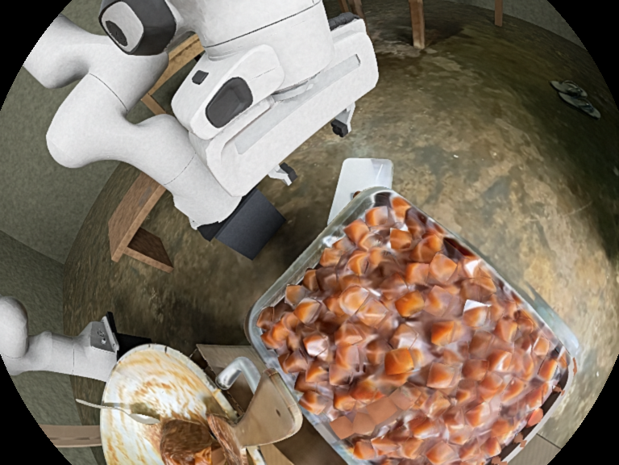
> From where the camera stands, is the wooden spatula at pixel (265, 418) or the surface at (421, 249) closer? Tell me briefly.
the wooden spatula at pixel (265, 418)
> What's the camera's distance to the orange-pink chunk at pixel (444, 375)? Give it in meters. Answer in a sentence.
Its depth is about 0.145 meters.
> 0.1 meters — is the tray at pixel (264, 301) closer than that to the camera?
nope
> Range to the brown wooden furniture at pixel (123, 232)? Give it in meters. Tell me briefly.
Looks like 0.504 meters.
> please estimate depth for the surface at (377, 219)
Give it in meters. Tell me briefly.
Looks like 0.251 meters.
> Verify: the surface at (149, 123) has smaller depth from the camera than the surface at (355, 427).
nope
